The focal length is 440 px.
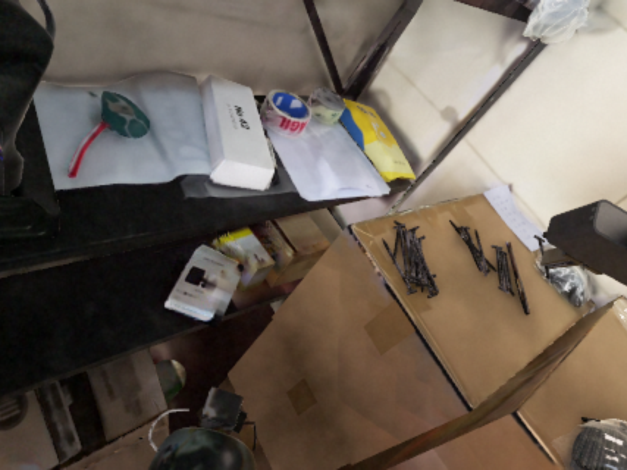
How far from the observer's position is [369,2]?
3.048 feet

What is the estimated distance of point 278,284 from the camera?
1143 mm

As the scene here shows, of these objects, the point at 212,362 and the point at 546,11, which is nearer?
the point at 546,11

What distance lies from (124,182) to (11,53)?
272 mm

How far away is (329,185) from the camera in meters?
0.828

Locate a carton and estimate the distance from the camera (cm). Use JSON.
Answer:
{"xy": [378, 397], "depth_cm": 65.6}

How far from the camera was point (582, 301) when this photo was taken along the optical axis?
0.782m

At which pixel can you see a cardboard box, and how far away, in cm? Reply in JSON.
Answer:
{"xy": [285, 417], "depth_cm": 87.1}

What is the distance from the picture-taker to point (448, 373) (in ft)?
1.820

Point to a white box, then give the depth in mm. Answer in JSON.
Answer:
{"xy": [223, 103], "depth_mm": 745}

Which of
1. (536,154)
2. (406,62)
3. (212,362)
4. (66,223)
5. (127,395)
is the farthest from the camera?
(212,362)

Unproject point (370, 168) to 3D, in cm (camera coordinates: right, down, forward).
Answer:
(12.2, -14.2, 93.8)

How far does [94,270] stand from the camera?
0.943 meters

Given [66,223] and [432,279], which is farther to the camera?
[432,279]

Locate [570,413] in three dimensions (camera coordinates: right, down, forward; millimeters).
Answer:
(308, 214, 534)

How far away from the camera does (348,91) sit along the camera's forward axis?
108.6 cm

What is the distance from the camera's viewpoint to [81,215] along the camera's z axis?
0.555 metres

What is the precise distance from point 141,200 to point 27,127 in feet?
0.536

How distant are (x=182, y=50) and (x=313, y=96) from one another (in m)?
0.295

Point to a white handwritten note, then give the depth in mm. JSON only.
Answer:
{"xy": [517, 222], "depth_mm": 866}

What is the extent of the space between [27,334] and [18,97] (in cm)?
60.6
